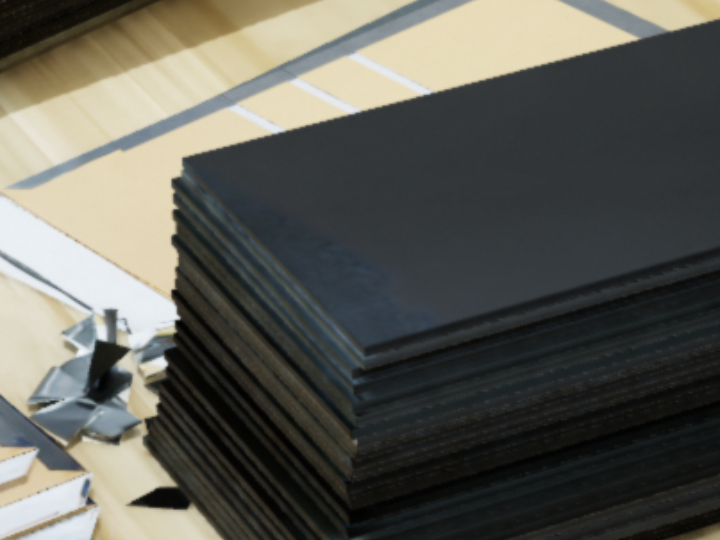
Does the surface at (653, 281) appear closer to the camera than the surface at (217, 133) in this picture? yes
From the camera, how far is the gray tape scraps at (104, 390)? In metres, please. 2.38
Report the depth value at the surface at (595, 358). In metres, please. 2.12
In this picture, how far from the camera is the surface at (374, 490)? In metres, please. 2.14
